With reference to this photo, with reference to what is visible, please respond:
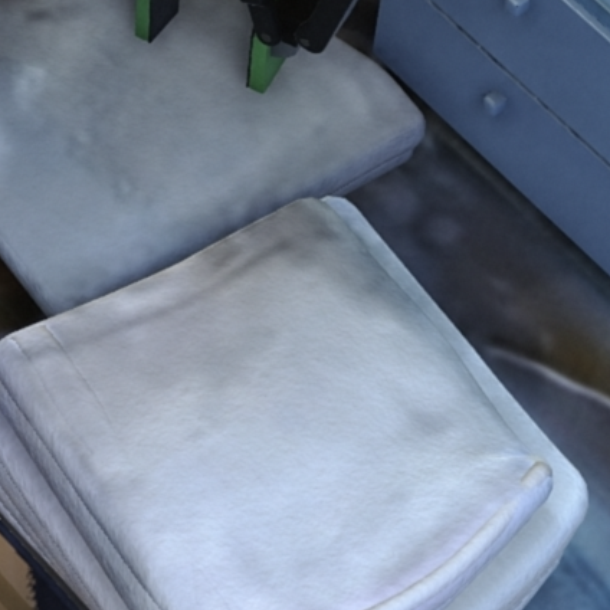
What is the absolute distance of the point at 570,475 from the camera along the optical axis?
0.952m

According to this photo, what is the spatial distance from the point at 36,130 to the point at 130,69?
0.056 metres

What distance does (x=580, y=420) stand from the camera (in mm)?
1039

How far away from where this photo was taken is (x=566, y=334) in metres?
1.063

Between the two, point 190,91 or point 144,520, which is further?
point 190,91

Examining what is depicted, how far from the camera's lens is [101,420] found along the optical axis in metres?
0.908

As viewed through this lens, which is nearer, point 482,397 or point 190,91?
point 482,397

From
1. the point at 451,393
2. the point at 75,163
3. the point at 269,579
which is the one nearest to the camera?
the point at 269,579

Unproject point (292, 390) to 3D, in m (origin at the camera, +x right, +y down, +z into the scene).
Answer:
(-0.005, 0.032, 0.928)

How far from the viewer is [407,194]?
109.9 centimetres

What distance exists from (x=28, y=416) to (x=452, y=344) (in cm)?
17.6

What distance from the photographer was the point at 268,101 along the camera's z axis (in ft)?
3.577

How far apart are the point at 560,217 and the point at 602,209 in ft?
0.108

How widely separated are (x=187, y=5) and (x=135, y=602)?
0.341 metres

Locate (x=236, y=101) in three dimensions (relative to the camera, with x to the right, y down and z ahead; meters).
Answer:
(-0.030, -0.089, 1.089)

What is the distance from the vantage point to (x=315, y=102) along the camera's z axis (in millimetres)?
1091

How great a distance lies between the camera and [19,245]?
103.4 cm

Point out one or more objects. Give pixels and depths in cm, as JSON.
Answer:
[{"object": "towel", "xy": [331, 484], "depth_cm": 90.3}]
